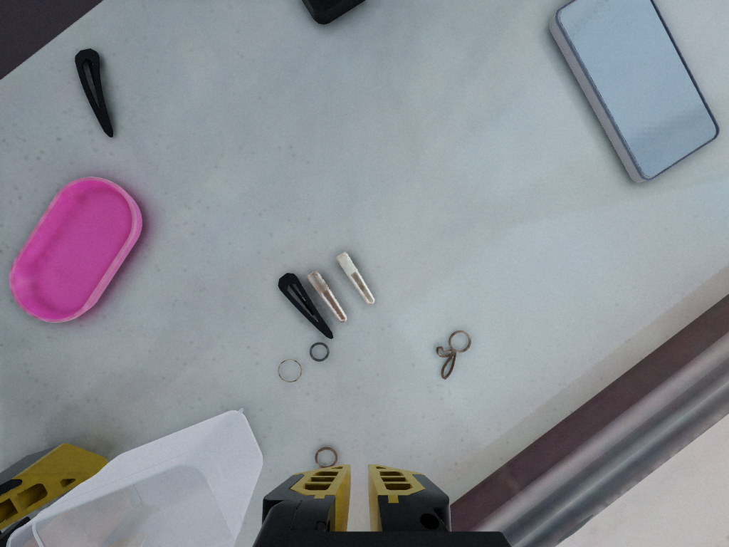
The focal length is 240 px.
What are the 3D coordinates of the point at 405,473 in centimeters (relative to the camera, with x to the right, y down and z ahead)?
(2.0, 9.8, 11.8)

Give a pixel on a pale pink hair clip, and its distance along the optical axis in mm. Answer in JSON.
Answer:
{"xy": [341, 316], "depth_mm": 207}

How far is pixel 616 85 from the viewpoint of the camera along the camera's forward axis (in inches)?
7.79

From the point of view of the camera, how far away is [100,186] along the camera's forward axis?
190 mm

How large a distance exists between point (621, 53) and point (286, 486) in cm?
37.2

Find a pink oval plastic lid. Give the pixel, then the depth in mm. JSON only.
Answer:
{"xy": [77, 273], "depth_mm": 196}

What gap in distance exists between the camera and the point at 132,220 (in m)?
0.19

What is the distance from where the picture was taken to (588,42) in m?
0.20

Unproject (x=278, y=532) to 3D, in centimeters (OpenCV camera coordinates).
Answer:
(-2.4, 7.2, 6.7)

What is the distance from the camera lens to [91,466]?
0.18m

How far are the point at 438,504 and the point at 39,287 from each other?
1.041ft

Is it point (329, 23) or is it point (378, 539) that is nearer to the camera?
point (378, 539)

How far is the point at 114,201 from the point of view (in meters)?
0.19

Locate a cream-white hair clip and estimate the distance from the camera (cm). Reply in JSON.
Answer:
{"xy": [345, 258], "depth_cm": 19.6}

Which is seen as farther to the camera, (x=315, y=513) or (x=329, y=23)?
(x=329, y=23)

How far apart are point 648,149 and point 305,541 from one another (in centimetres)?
33.7

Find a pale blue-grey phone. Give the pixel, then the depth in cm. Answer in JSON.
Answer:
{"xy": [608, 68], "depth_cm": 19.7}

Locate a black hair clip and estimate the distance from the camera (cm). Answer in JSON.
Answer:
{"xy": [310, 306], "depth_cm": 20.2}

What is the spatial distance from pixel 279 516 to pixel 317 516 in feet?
0.04

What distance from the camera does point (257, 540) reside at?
66mm

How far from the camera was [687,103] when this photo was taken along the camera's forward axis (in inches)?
7.90

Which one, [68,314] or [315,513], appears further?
[68,314]
